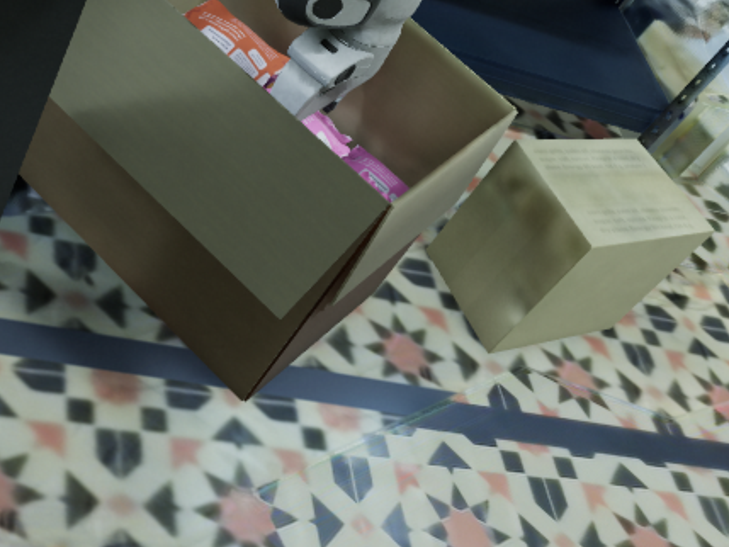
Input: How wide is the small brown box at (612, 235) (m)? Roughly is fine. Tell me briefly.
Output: That'd be about 0.4 m.
